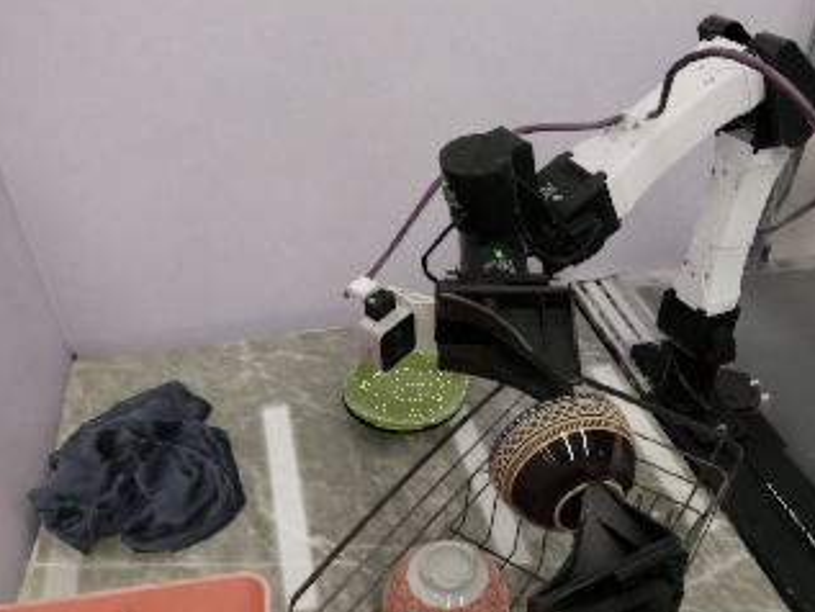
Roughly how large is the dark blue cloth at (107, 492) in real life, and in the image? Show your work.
Actual span ≈ 20.9 cm
Edges: (41, 519), (230, 443)
Span in the image = √((230 - 41)² + (519 - 443)²) = 204 px
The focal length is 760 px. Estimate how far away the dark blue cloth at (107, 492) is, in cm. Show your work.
Depth = focal length · actual span / span in the image = 760 · 20.9 / 204 = 77.9 cm
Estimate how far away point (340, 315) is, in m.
1.118
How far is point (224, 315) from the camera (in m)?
1.055
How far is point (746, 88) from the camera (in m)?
0.672
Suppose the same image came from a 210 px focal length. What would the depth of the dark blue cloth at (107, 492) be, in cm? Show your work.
Depth = focal length · actual span / span in the image = 210 · 20.9 / 204 = 21.5 cm
